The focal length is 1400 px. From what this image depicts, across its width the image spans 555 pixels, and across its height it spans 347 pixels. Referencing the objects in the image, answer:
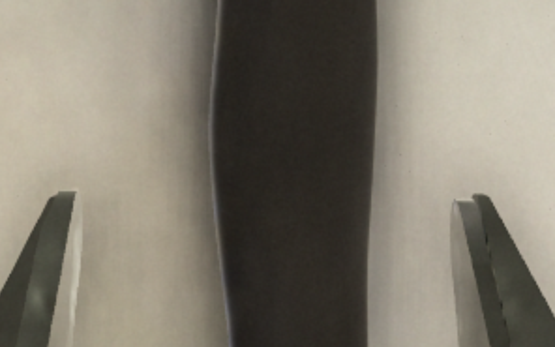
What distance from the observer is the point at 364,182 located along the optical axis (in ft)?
0.48

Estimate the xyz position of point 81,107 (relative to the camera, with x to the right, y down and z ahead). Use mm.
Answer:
(-22, -7, 156)

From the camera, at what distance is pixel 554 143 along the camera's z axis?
15.8 centimetres

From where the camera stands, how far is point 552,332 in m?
0.12

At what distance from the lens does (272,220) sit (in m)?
0.14

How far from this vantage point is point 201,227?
0.524ft

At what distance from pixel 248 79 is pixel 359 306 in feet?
0.09

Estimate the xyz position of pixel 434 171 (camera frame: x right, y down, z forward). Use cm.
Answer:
(1.8, 0.0, 15.8)

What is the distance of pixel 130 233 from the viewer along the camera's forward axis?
16.0 centimetres

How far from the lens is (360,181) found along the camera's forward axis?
0.479 feet

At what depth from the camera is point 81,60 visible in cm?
15.5

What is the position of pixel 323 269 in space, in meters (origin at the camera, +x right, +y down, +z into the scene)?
(0.005, 0.010, 0.146)

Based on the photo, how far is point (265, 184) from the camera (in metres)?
0.14
